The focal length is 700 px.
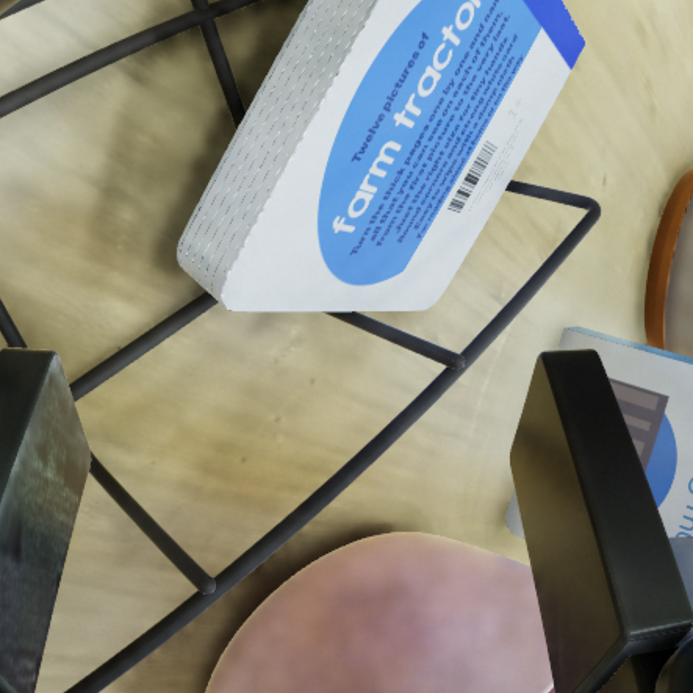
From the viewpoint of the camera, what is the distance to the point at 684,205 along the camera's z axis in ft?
1.043

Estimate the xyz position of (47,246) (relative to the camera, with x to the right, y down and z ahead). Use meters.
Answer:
(-0.060, -0.018, 0.131)

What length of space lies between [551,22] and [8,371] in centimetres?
14.3

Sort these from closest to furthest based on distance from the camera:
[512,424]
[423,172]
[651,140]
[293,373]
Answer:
1. [423,172]
2. [293,373]
3. [512,424]
4. [651,140]

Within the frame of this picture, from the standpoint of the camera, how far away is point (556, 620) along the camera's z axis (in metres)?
0.072

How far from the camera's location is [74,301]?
0.138m

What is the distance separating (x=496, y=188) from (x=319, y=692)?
0.139 metres

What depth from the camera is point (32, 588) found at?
6.8 cm

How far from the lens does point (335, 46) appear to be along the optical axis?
10.4 cm

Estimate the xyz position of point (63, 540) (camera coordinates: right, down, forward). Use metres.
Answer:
(-0.033, 0.025, 0.079)

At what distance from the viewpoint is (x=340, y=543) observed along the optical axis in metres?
0.223

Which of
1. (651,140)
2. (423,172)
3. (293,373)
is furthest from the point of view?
(651,140)

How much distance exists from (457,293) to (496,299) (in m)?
0.024

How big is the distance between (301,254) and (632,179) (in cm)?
22.5

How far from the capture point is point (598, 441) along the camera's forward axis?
0.229ft

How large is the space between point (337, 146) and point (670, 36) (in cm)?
26.8

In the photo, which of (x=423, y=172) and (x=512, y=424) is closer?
(x=423, y=172)

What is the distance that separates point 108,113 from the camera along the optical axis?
0.428ft

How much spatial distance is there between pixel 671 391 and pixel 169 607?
0.187 metres

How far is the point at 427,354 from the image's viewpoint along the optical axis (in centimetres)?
14.7

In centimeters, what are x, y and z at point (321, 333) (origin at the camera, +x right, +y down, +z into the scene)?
(-0.7, -0.3, 18.9)

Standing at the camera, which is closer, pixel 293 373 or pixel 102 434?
pixel 102 434

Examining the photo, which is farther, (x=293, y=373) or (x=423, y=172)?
(x=293, y=373)
